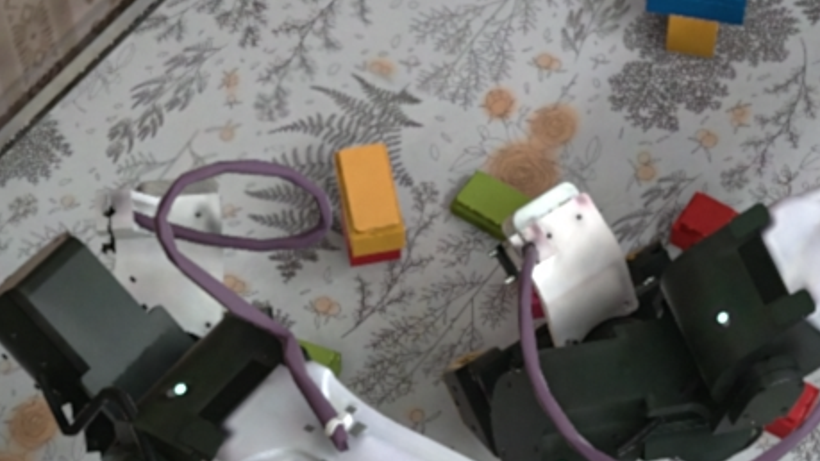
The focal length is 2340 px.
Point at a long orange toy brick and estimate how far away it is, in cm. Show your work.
Position in the image: (372, 208)
Edges: (358, 146), (380, 251)
Span in pixels = √((380 − 358)² + (251 − 146)²) = 107 px
True span ≈ 6.6 cm
Distance = focal length × true span ÷ span in pixels = 2340 × 6.6 ÷ 107 = 144.3 cm
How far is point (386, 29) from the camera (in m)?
1.539
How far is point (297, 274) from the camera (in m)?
1.427
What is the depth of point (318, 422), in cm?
95.1
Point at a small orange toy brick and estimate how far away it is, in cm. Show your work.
Position in the image: (683, 34)
Edges: (668, 32), (716, 40)
Span in pixels = √((716 − 668)² + (40 − 32)²) = 49 px
True span ≈ 3.1 cm
Distance = focal length × true span ÷ span in pixels = 2340 × 3.1 ÷ 49 = 148.0 cm
